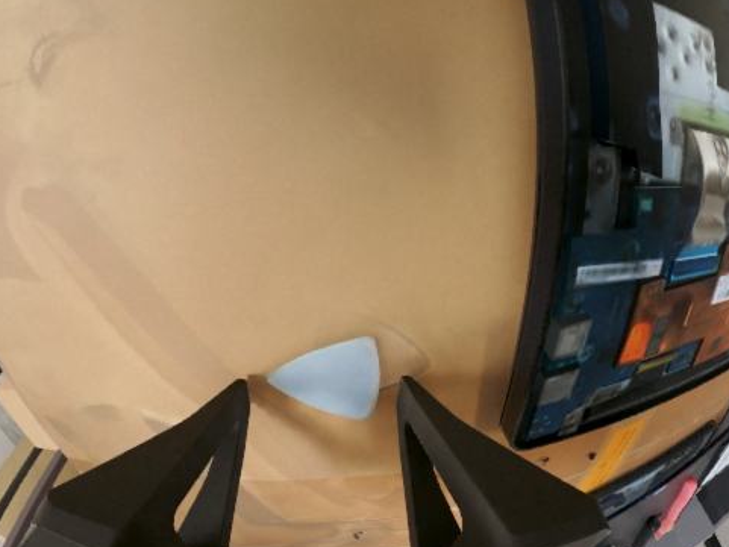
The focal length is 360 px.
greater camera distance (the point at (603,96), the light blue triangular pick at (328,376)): light blue triangular pick at (328,376)
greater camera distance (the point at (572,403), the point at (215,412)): point at (572,403)
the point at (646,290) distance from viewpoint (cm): 8.9
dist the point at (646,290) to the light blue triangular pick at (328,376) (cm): 10.7
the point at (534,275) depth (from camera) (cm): 9.3
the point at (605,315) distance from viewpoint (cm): 9.4
